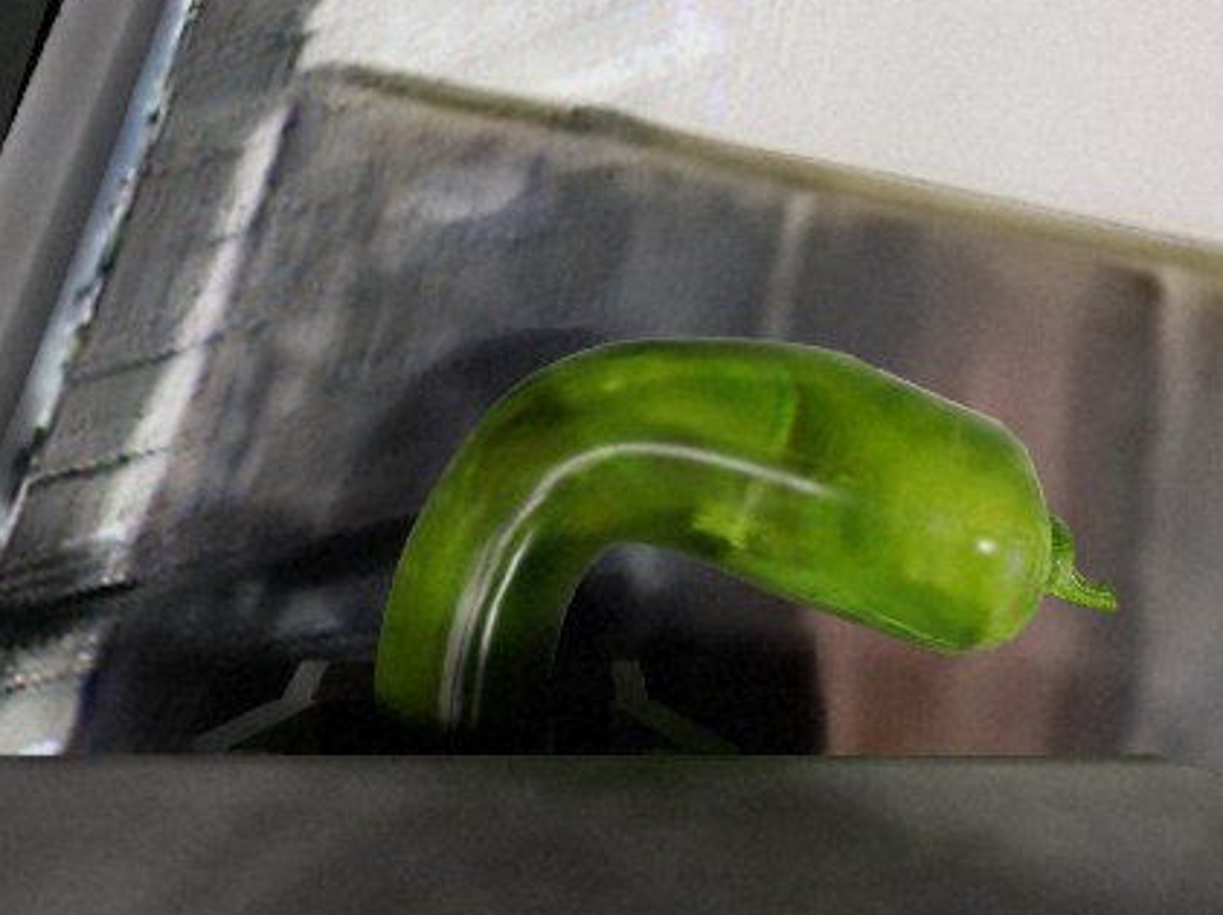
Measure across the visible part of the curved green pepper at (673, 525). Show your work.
True span: about 10.2 cm
Endpoints: (389, 592), (1022, 443)
Span in pixels = sqrt((1022 - 389)^2 + (592 - 443)^2) = 650 px
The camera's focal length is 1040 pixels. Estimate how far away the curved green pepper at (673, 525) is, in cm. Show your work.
Distance from the camera = focal length * true span / span in pixels = 1040 * 10.2 / 650 = 16.3 cm
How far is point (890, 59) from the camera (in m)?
0.26
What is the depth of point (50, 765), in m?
0.13
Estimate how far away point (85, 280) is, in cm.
24.9
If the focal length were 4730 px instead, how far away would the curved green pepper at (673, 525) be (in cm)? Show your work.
Distance from the camera = focal length * true span / span in pixels = 4730 * 10.2 / 650 = 74.2 cm
